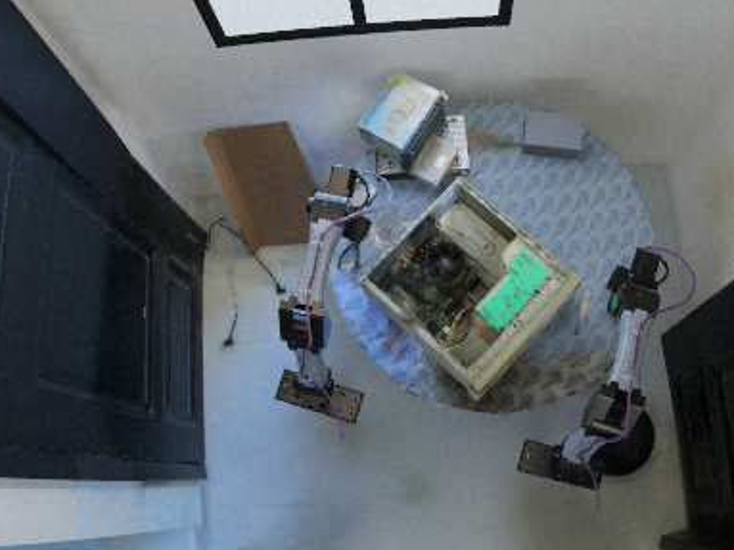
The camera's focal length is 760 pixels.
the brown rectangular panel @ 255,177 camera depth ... 7.9 feet
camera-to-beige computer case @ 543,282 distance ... 5.7 feet
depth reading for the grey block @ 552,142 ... 6.3 feet
